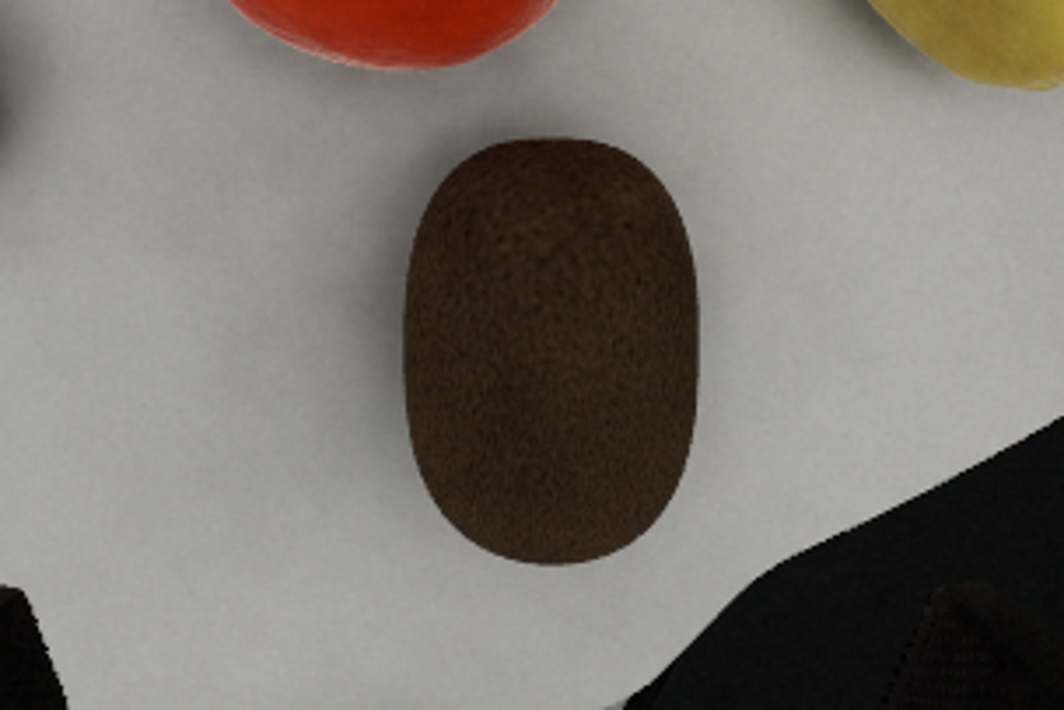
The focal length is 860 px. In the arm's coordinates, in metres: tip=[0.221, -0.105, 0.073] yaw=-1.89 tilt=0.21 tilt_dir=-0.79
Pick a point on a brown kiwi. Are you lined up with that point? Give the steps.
Brown kiwi: pixel (523, 267)
Spot straight below the gripper: (444, 455)
Error right in the image: about 0.012 m
Error up in the image: about 0.033 m
Image right, in the arm's axes = (cos(yaw), sin(yaw)) = (cos(-1.89), sin(-1.89)) = (-0.314, -0.949)
Image up, in the arm's axes = (-sin(yaw), cos(yaw)) = (0.949, -0.314)
Move = error right * image right + error up * image up = 0.012 * (-0.314, -0.949) + 0.033 * (0.949, -0.314) = (0.028, -0.022) m
Goal = tip + move = (0.221, -0.105) + (0.028, -0.022) = (0.249, -0.127) m
Length of the move = sqrt(0.028^2 + (-0.022)^2) = 0.036 m
Lined up (within 0.02 m)? 0.036 >= 0.02, so no
